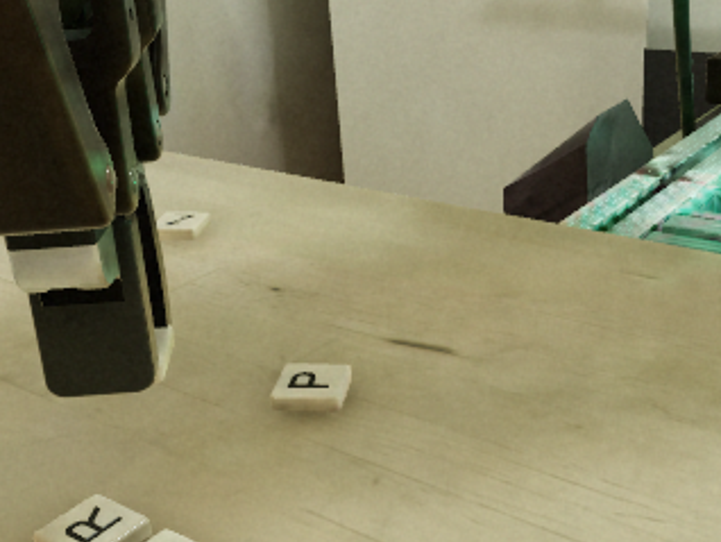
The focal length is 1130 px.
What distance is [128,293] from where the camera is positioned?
0.213 m

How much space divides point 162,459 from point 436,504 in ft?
0.237

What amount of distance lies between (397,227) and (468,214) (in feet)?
0.094

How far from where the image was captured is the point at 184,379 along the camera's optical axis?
0.323 m

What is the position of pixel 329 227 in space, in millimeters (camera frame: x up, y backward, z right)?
(16, -427, -12)

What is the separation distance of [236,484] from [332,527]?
3.0cm

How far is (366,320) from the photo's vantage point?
0.350 meters

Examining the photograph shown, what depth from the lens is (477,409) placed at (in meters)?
0.296

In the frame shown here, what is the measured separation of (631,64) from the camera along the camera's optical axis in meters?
1.998

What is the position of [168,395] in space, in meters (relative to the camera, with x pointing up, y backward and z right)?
(-0.035, -0.315, -0.054)

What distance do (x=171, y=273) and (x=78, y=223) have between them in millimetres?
218

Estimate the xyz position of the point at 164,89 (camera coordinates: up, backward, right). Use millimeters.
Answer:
(40, -245, -43)

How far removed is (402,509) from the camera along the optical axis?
25.8 cm

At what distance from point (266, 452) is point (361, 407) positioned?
0.031 m

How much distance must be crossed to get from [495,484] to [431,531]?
0.023 metres

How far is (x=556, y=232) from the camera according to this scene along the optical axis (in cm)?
40.6

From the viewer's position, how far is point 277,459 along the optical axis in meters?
0.281

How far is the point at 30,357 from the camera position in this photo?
34.4 cm
